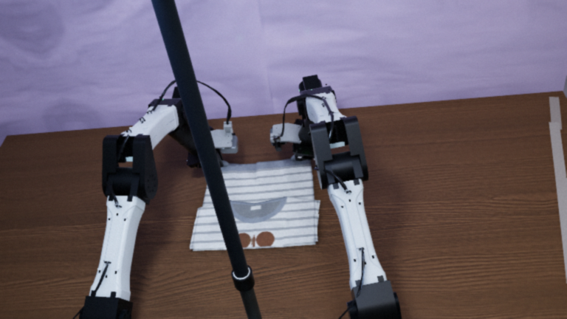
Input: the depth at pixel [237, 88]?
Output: About 1.72 m.
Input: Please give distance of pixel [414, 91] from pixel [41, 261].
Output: About 1.05 m apart.
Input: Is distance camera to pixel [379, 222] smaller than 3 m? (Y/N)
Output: Y
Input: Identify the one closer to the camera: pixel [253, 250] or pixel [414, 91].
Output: Pixel [253, 250] is the nearer one.
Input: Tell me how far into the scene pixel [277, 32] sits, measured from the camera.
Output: Somewhere near 1.59 m.
